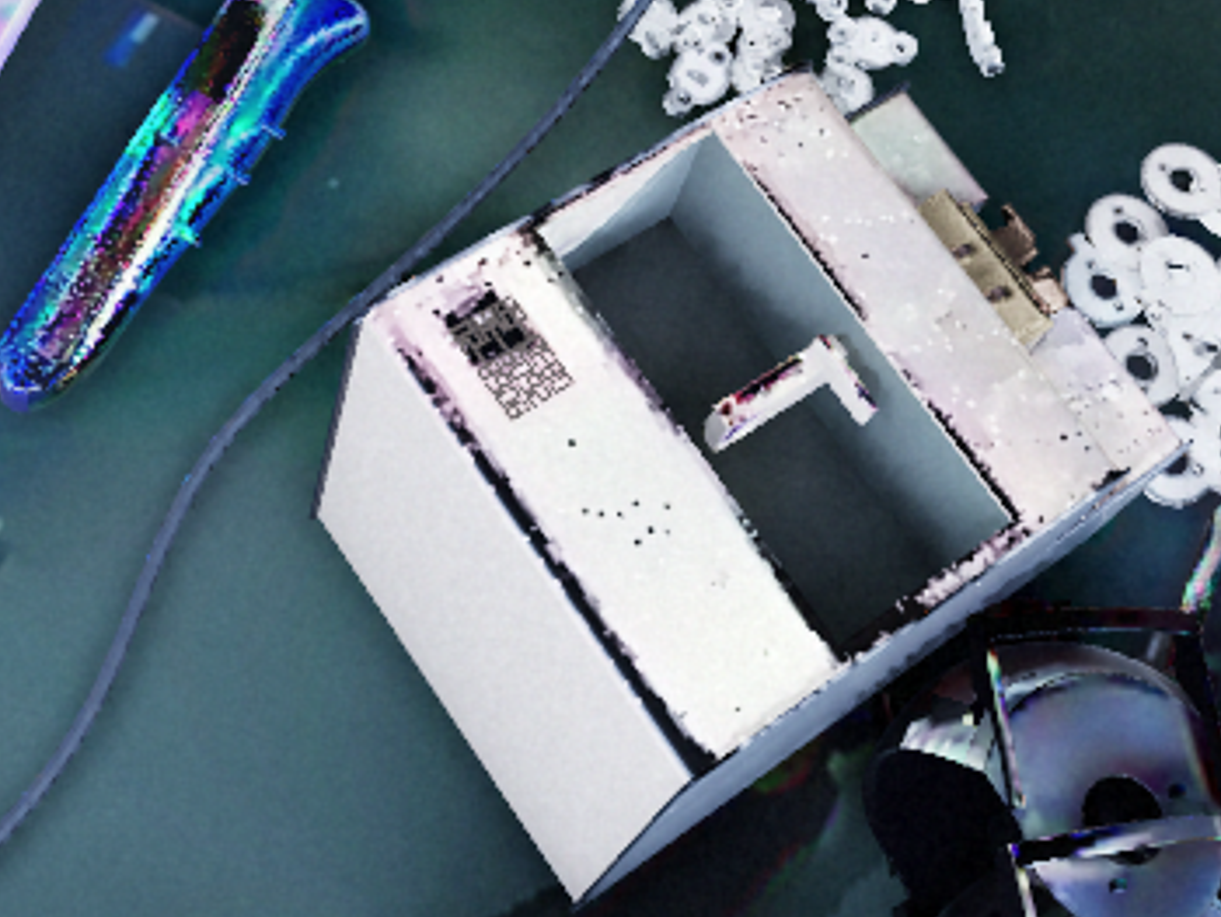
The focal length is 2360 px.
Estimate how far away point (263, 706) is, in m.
0.62
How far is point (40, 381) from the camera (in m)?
0.63
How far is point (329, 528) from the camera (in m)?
0.64
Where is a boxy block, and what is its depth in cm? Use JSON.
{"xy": [877, 381], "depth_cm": 55.7}
